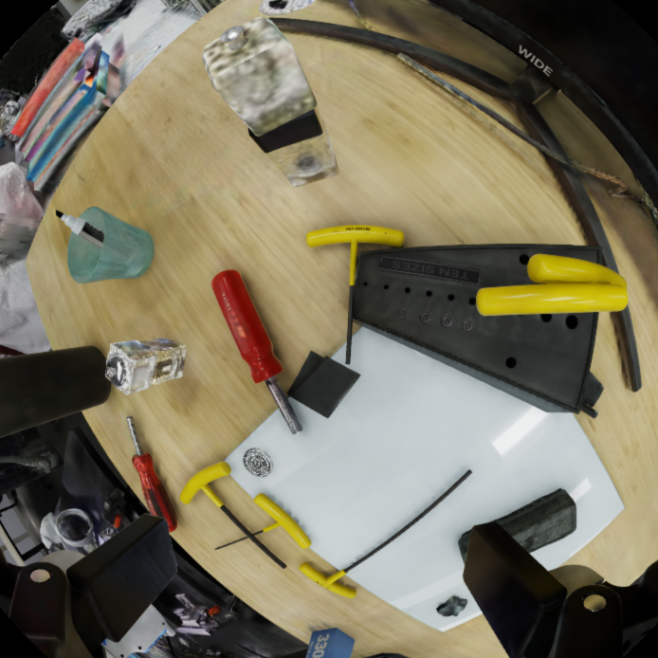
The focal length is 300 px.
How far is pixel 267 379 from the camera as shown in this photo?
0.246 metres

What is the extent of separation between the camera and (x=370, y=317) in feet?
0.742

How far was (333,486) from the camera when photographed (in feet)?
0.845

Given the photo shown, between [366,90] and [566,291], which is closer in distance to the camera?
[566,291]

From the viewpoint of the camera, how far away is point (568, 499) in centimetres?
18.9

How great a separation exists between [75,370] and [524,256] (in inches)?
18.19

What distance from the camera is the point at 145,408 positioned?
306 millimetres

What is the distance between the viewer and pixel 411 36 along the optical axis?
215mm

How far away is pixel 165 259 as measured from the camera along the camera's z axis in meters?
0.286

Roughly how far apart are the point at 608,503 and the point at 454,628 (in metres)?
0.273

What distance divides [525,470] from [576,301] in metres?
0.208

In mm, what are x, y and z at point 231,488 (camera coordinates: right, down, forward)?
(-109, 177, 287)

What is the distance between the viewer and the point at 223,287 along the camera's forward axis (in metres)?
0.241

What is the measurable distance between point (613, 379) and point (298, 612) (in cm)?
49.2

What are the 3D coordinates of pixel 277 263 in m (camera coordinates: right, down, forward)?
(-0.046, -0.059, 0.260)
